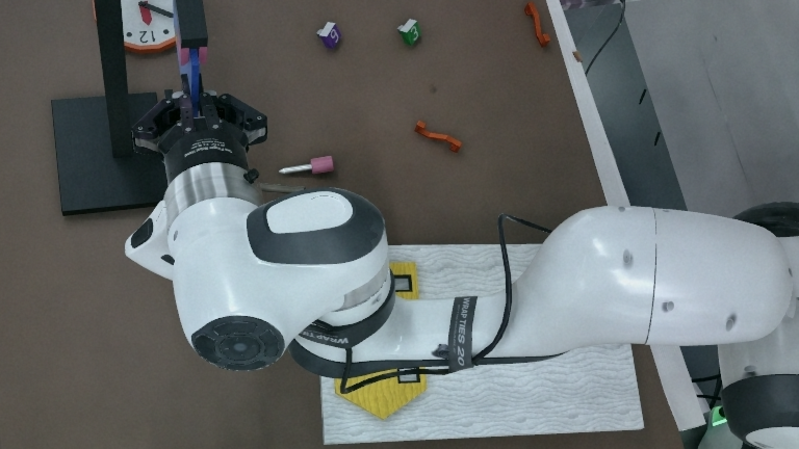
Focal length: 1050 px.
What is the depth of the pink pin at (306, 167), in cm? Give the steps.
Physical size: about 7.0 cm
Edges: (278, 172), (332, 163)
Apparent size = sqrt((332 - 278)^2 + (172 - 163)^2) = 55 px
Depth = focal length * physical size / apparent size = 1050 * 7.0 / 55 = 133.6 cm
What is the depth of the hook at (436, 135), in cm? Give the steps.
Physical size: about 6.5 cm
Edges: (416, 125), (459, 148)
Apparent size = sqrt((459 - 416)^2 + (148 - 125)^2) = 49 px
Depth = focal length * physical size / apparent size = 1050 * 6.5 / 49 = 139.3 cm
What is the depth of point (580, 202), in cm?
141.7
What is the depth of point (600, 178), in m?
1.438
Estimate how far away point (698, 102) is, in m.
2.215
